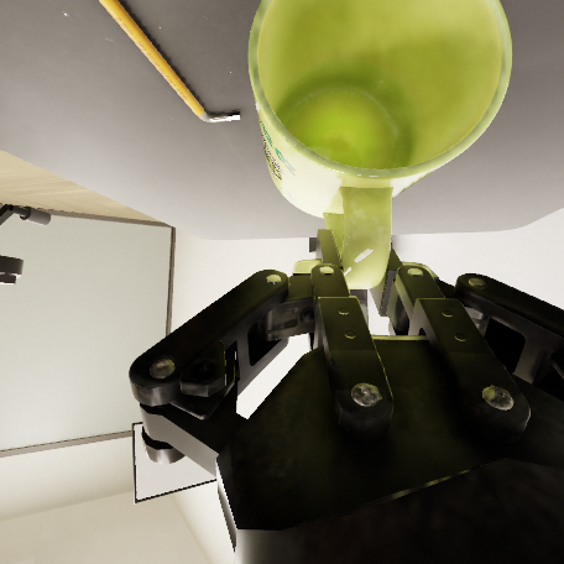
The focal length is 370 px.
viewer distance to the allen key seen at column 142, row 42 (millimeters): 202
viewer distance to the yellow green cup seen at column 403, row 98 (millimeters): 188
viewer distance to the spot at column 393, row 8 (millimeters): 141
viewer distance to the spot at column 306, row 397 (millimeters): 85
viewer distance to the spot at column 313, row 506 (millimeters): 65
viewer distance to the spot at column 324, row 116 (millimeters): 199
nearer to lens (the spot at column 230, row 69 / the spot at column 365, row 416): spot at column 365, row 416
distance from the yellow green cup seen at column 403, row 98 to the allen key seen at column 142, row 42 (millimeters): 156
